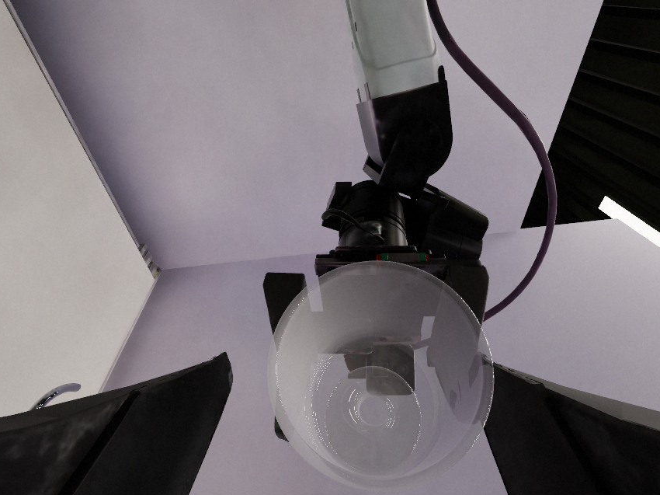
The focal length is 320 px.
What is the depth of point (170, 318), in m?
0.65
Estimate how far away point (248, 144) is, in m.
0.63
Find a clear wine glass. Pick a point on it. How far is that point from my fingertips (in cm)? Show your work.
Where the fingertips would meet: at (350, 353), depth ≈ 10.9 cm
Clear wine glass: at (387, 374), depth ≈ 16.4 cm
Forward = object depth − fingertip depth = 16.4 − 10.9 = 5.5 cm
Right of the fingertips ≈ 1.7 cm
Down from the fingertips ≈ 2.9 cm
Distance = √(forward² + right² + down²) = √(5.5² + 1.7² + 2.9²) = 6.4 cm
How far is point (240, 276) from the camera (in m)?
0.75
